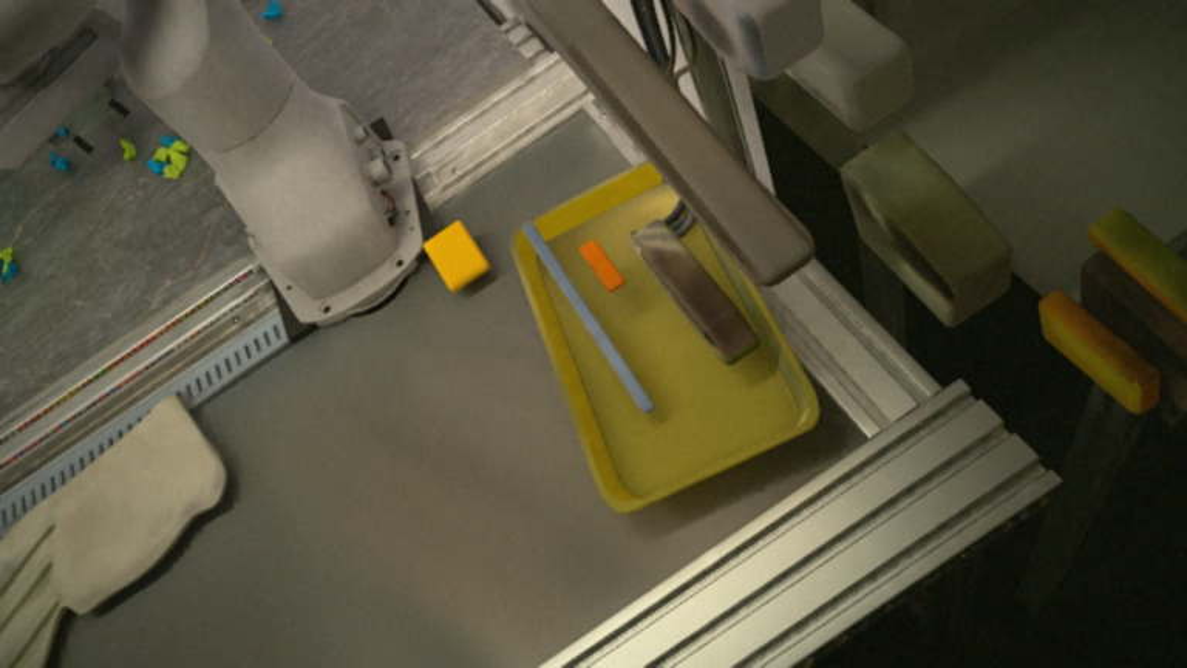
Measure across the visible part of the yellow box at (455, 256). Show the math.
True span ≈ 4.0 cm
Edges: (437, 269), (475, 243)
Apparent span = sqrt((475 - 437)^2 + (269 - 243)^2) = 46 px
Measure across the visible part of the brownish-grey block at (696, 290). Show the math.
True span ≈ 3.3 cm
Edges: (677, 306), (712, 277)
Apparent span = sqrt((712 - 677)^2 + (306 - 277)^2) = 45 px
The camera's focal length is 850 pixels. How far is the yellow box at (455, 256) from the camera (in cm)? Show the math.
Depth = focal length * true span / apparent span = 850 * 4.0 / 46 = 73.9 cm
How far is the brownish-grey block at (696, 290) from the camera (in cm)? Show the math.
Depth = focal length * true span / apparent span = 850 * 3.3 / 45 = 62.3 cm
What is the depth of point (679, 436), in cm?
60.3
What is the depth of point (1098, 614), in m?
1.128
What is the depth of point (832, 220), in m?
1.551
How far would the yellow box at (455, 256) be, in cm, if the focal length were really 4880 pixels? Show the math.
Depth = focal length * true span / apparent span = 4880 * 4.0 / 46 = 424.3 cm
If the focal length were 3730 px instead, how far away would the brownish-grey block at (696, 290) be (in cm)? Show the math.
Depth = focal length * true span / apparent span = 3730 * 3.3 / 45 = 273.5 cm
